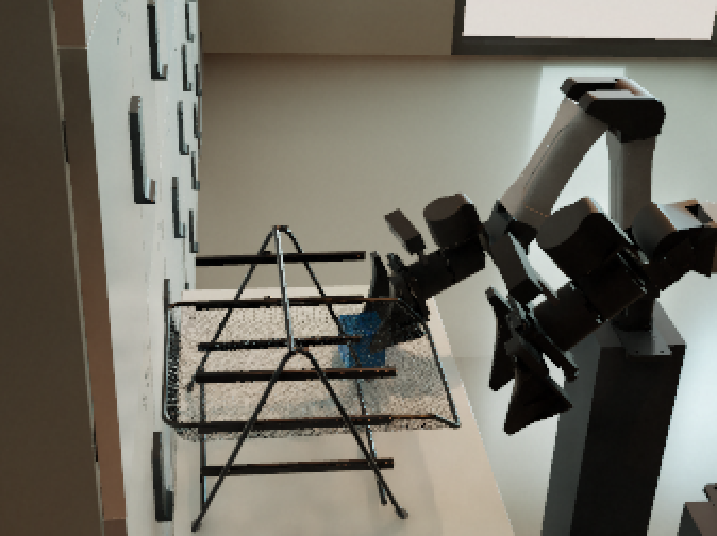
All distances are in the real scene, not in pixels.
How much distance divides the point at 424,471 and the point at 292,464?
0.21 meters

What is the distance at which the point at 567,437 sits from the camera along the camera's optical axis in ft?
6.23

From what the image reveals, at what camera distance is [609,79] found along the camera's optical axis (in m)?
1.59

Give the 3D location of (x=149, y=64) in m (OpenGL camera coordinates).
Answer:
(-0.274, 0.268, -1.521)

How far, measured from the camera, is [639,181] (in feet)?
5.33

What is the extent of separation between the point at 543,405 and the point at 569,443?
0.76m

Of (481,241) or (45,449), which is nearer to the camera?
(45,449)

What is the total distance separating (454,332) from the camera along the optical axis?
10.388 feet

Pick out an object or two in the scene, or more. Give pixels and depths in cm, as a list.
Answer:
- white locker door (90,75): 83.8 cm
- black mesh rack (375,373): 126.0 cm

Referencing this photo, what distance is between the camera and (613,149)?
1.61m

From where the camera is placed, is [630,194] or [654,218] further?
[630,194]

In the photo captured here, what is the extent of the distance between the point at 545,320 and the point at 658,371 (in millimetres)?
676

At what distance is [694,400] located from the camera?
2910 millimetres

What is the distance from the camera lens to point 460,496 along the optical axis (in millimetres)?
1397

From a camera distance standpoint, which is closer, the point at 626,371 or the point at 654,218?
the point at 654,218

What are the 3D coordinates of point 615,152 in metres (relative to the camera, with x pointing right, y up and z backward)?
(0.369, 0.166, -1.607)

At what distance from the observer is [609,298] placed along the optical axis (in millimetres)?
1123

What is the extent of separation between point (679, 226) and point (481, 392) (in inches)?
73.11
